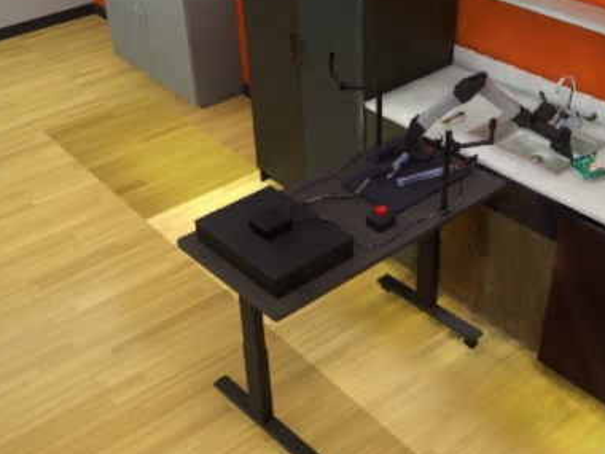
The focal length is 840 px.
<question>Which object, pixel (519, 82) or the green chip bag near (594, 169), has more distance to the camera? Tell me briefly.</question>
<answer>Pixel (519, 82), it's more distant.</answer>
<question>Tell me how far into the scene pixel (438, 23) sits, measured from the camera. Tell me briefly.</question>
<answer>That's 4.05m.</answer>
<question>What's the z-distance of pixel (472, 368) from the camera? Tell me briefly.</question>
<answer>I'd estimate 3.71m.</answer>
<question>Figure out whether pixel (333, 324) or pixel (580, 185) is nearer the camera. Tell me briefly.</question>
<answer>It's pixel (580, 185).</answer>
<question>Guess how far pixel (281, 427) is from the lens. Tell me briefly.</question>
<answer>Estimated at 3.39m.</answer>
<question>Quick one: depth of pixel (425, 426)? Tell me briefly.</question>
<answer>That's 3.46m.</answer>
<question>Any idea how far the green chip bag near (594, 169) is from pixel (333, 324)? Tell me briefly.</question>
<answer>About 1.40m.</answer>
